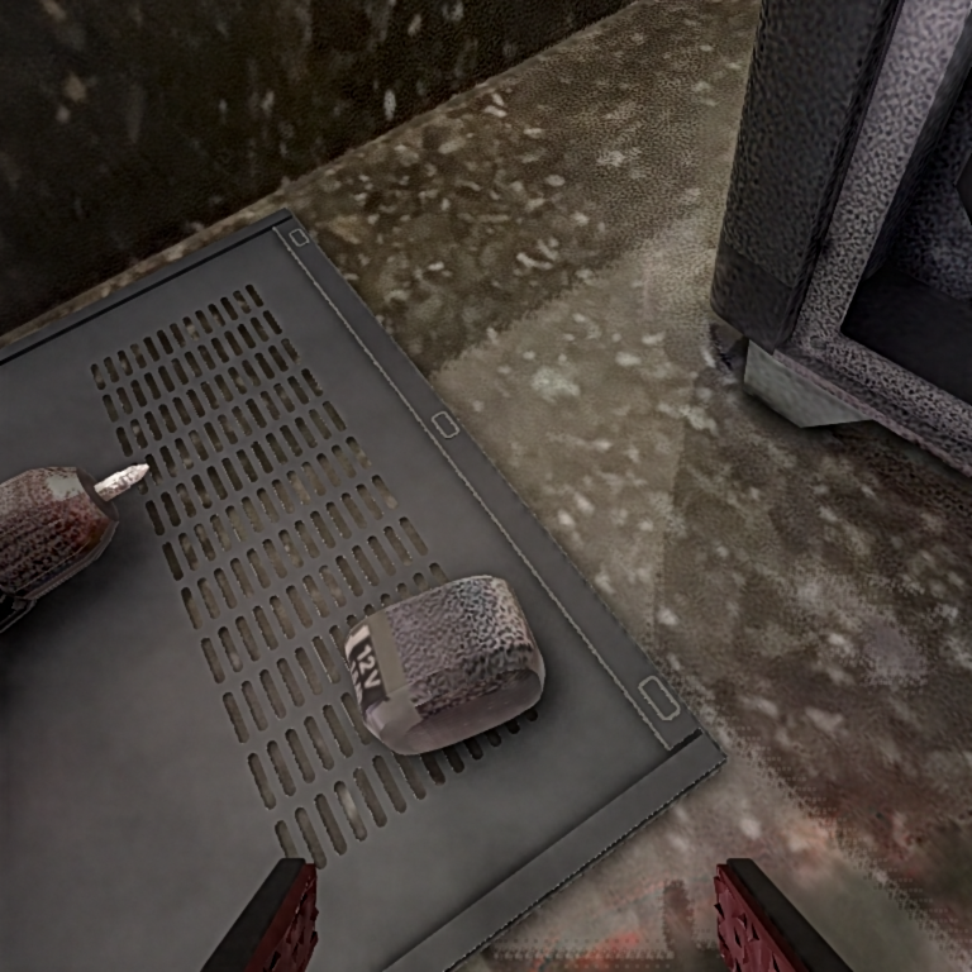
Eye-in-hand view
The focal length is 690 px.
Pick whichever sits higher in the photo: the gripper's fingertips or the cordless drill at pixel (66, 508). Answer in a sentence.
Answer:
In the photo, the cordless drill at pixel (66, 508) appears higher than the gripper's fingertips.
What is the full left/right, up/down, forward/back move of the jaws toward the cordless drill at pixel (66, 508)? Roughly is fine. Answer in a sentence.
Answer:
Along the gripper's own axes, the cordless drill at pixel (66, 508) is offset from the fingertips by 0.15 m to the left, 0.08 m up and 0.10 m forward.
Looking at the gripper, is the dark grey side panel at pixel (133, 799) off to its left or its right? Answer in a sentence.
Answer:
Relative to the end effector, the dark grey side panel at pixel (133, 799) falls on the left.
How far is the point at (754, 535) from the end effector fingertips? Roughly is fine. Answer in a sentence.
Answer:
From the fingertips, the distance to the point at (754, 535) comes to 0.15 m.
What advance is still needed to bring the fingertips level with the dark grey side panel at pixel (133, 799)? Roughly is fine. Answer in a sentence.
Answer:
Along the tool axis, the dark grey side panel at pixel (133, 799) sits beyond the tool tip by 0.09 m.
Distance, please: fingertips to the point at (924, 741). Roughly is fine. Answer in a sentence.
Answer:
The distance from the fingertips to the point at (924, 741) is 0.14 m.
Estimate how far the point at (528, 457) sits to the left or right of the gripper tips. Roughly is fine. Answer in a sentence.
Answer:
The TCP must translate sideways to align with the point at (528, 457), by 0.01 m to the right.
